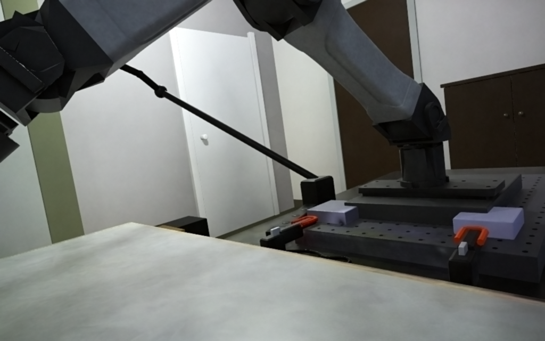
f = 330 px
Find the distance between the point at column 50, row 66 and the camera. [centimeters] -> about 21.7 centimeters
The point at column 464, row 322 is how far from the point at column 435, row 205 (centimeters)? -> about 23.1 centimeters
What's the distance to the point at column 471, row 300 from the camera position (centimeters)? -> about 25.8 centimeters
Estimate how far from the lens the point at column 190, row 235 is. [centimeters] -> about 57.1 centimeters
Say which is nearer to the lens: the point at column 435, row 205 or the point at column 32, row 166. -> the point at column 435, row 205
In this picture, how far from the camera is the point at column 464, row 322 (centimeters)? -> about 23.2 centimeters
